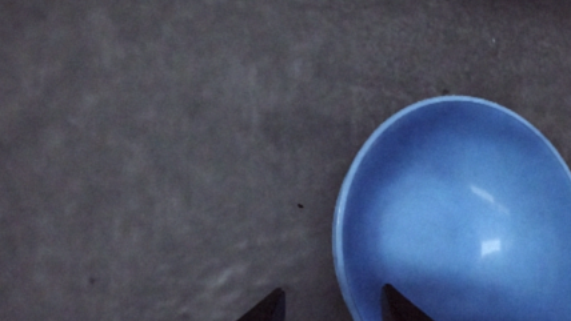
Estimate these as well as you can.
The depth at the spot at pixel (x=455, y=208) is 0.207 m.
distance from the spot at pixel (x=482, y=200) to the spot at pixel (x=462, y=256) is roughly 0.036 m
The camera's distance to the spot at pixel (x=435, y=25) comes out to 0.237 m.
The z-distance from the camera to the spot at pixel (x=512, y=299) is 0.180 m.
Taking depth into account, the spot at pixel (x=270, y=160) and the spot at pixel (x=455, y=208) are 0.114 m apart.
